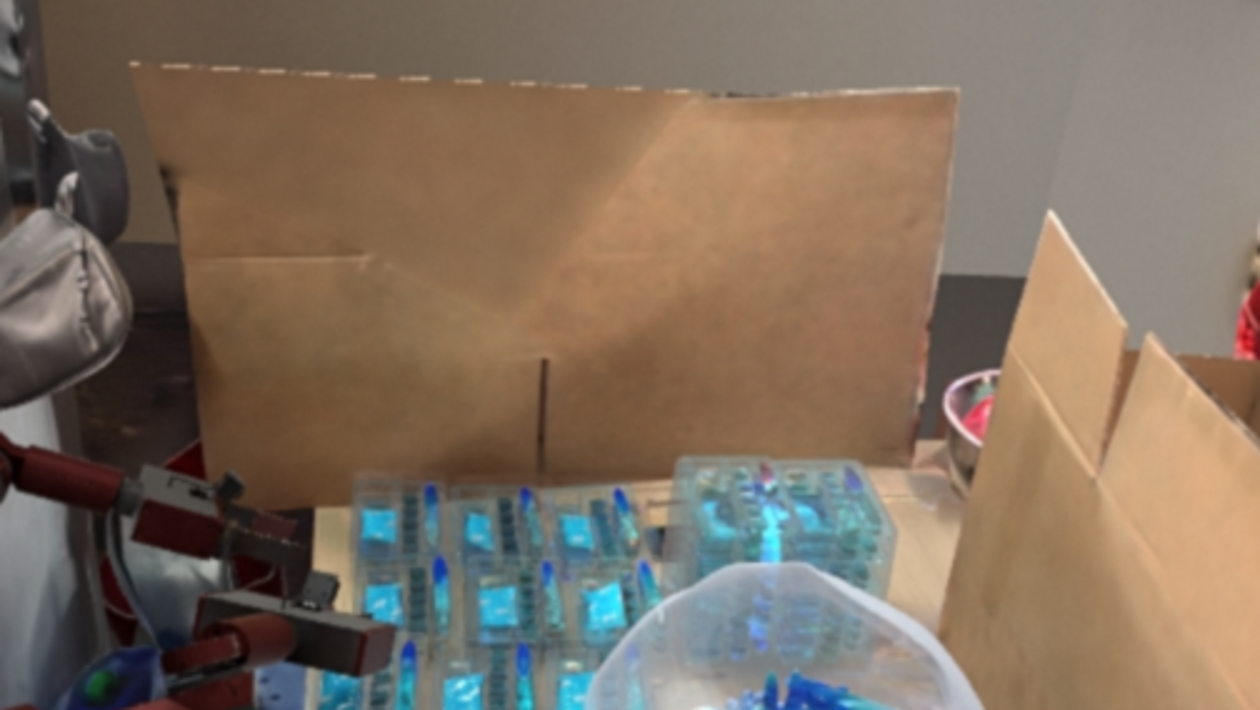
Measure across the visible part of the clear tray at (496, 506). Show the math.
Physical span ~ 11.3 cm
Edge pixels: (450, 524), (544, 518)
Apparent span = sqrt((544 - 450)**2 + (524 - 518)**2) = 94 px
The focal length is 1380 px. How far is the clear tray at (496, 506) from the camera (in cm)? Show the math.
Depth = focal length * physical span / apparent span = 1380 * 11.3 / 94 = 165.9 cm
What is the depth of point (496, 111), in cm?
147.1
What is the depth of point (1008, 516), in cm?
143.7
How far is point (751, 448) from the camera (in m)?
1.886
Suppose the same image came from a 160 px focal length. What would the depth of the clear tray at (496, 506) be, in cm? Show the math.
Depth = focal length * physical span / apparent span = 160 * 11.3 / 94 = 19.2 cm
